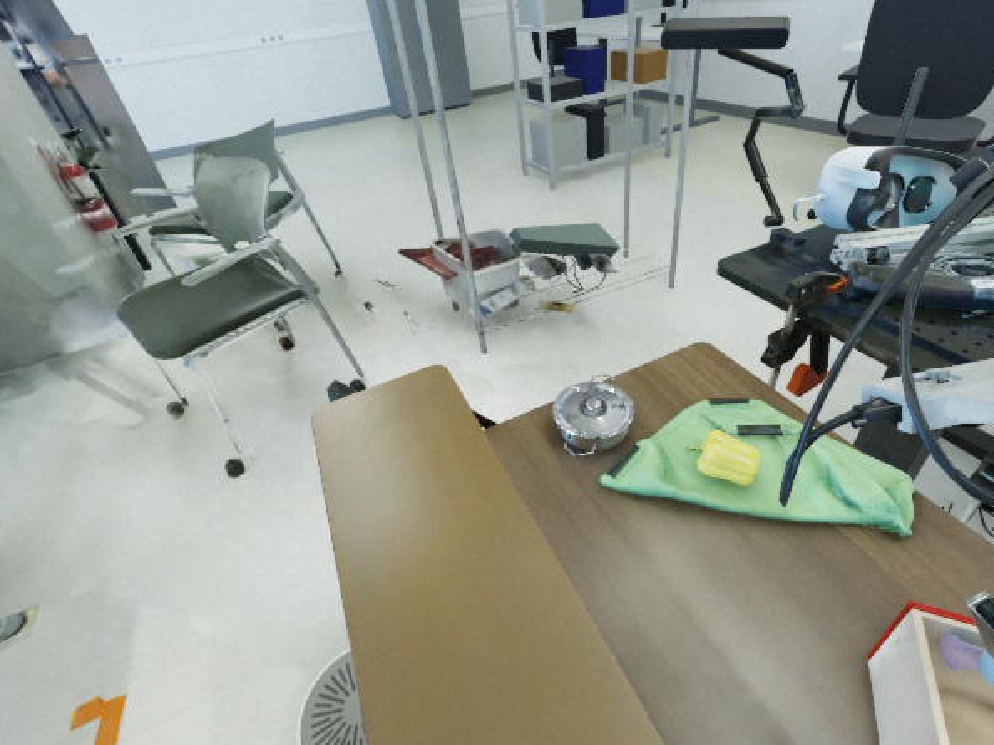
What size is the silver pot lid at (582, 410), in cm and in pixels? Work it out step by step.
Real size ≈ 9.8 cm
Edge pixels: (553, 410), (633, 410)
Apparent size = 633 - 553 = 80 px
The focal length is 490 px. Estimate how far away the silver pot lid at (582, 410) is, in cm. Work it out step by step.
Distance from the camera = focal length × real size / apparent size = 490 × 9.8 / 80 = 60.0 cm
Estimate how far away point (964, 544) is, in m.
0.47
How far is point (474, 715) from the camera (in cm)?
28.6
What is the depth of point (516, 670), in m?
0.30
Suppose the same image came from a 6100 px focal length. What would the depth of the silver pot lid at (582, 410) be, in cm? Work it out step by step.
Distance from the camera = focal length × real size / apparent size = 6100 × 9.8 / 80 = 747.3 cm
